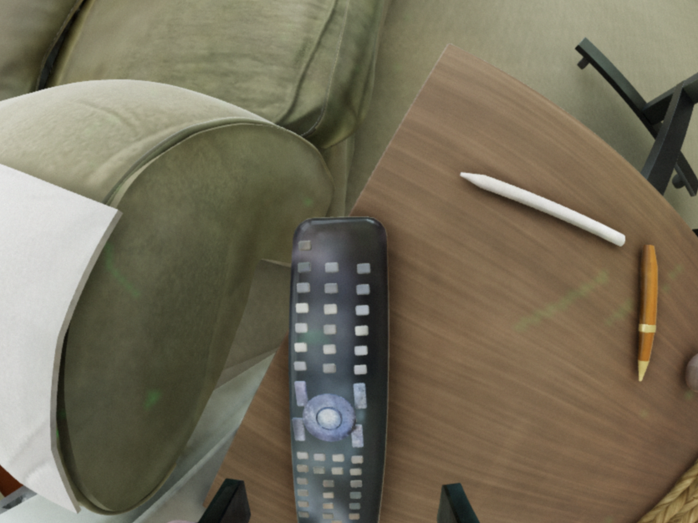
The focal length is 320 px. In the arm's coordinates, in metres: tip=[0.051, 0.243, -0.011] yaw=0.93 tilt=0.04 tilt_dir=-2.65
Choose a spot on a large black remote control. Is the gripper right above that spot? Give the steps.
Large black remote control: pixel (348, 446)
Where the gripper would land: (350, 437)
Error right in the image ≈ -0.002 m
Error up in the image ≈ -0.006 m
Image right, in the arm's axes = (cos(yaw), sin(yaw)) = (cos(0.93), sin(0.93)) = (0.598, 0.802)
Image up, in the arm's axes = (-sin(yaw), cos(yaw)) = (-0.802, 0.598)
Move = error right × image right + error up × image up = -0.002 × (0.598, 0.802) + (-0.006) × (-0.802, 0.598) = (0.004, -0.005) m
Goal = tip + move = (0.051, 0.243) + (0.004, -0.005) = (0.055, 0.238) m
Distance to move = √(0.004² + (-0.005)²) = 0.006 m
Lined up (within 0.02 m)? 0.006 < 0.02, so yes
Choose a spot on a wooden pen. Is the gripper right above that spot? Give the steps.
Wooden pen: pixel (645, 322)
Where the gripper would land: (350, 437)
Error right in the image ≈ 0.210 m
Error up in the image ≈ 0.052 m
Image right, in the arm's axes = (cos(yaw), sin(yaw)) = (cos(0.93), sin(0.93)) = (0.598, 0.802)
Image up, in the arm's axes = (-sin(yaw), cos(yaw)) = (-0.802, 0.598)
Move = error right × image right + error up × image up = 0.210 × (0.598, 0.802) + 0.052 × (-0.802, 0.598) = (0.084, 0.200) m
Goal = tip + move = (0.051, 0.243) + (0.084, 0.200) = (0.135, 0.443) m
Distance to move = √(0.084² + 0.200²) = 0.217 m
Lined up (within 0.02 m)? 0.217 ≥ 0.02, so no
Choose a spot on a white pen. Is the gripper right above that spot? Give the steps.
White pen: pixel (497, 189)
Where the gripper would land: (350, 437)
Error right in the image ≈ 0.084 m
Error up in the image ≈ 0.136 m
Image right, in the arm's axes = (cos(yaw), sin(yaw)) = (cos(0.93), sin(0.93)) = (0.598, 0.802)
Image up, in the arm's axes = (-sin(yaw), cos(yaw)) = (-0.802, 0.598)
Move = error right × image right + error up × image up = 0.084 × (0.598, 0.802) + 0.136 × (-0.802, 0.598) = (-0.059, 0.149) m
Goal = tip + move = (0.051, 0.243) + (-0.059, 0.149) = (-0.008, 0.392) m
Distance to move = √((-0.059)² + 0.149²) = 0.160 m
Lined up (within 0.02 m)? 0.160 ≥ 0.02, so no
